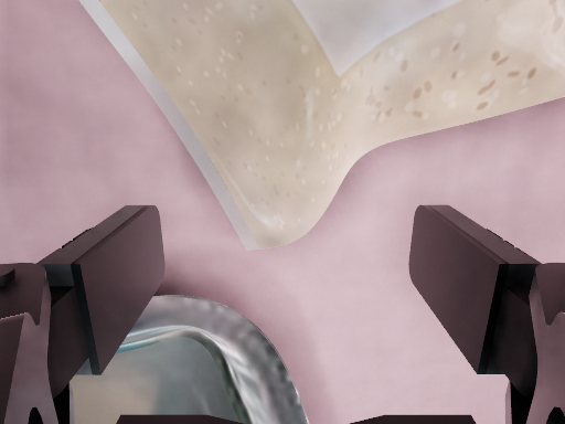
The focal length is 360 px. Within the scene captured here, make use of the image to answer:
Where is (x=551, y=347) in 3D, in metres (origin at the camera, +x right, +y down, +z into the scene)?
(0.028, 0.014, 0.037)

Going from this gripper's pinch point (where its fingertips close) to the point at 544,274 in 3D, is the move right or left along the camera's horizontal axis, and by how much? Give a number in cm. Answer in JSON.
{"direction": "right", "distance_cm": 3.7}

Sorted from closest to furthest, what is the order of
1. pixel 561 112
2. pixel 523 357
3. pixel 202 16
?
pixel 523 357
pixel 202 16
pixel 561 112

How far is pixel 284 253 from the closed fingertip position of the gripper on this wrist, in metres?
0.032

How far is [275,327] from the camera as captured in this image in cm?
13.8

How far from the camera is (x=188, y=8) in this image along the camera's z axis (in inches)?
3.59

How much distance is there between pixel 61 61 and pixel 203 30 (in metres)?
0.048

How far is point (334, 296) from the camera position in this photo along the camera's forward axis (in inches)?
5.25

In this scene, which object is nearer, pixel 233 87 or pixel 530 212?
pixel 233 87

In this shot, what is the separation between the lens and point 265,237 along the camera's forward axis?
0.118m

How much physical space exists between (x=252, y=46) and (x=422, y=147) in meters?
0.062

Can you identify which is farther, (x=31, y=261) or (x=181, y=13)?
(x=31, y=261)

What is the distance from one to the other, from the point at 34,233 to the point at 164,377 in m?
0.072

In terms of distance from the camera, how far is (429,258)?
0.085m

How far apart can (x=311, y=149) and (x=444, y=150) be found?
0.047 meters

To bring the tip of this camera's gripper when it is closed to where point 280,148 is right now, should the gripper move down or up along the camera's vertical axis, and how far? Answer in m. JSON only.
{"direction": "up", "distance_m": 0.026}

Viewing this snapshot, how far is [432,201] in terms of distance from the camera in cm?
12.1

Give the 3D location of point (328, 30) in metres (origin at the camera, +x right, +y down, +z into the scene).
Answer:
(0.011, -0.043, 0.086)

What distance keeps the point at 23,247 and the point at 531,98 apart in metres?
0.170

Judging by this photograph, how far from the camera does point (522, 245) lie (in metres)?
0.126

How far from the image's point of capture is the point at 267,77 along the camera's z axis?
0.094m

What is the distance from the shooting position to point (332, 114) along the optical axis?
0.309 feet

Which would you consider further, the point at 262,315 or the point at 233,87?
the point at 262,315

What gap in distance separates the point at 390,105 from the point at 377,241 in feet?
0.161

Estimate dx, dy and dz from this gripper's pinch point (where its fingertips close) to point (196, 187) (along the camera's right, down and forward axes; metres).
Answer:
(-0.029, -0.016, 0.022)

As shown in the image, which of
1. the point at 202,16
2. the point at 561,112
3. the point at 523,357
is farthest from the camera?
the point at 561,112

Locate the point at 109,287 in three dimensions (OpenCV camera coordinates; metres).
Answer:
(-0.033, 0.014, 0.068)
